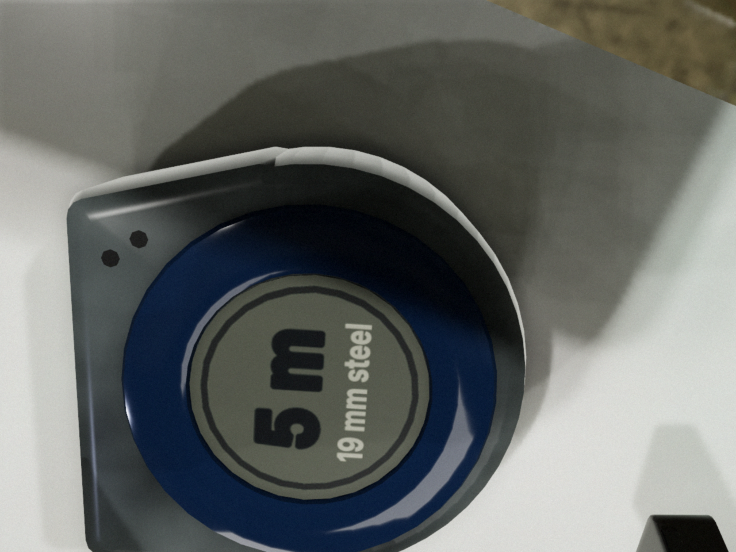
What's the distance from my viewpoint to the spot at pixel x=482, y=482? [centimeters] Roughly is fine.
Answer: 12
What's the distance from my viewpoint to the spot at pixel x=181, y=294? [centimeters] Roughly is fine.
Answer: 10
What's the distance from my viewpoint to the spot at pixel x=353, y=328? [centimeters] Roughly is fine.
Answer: 11
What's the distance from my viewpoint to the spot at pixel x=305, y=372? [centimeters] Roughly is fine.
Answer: 11
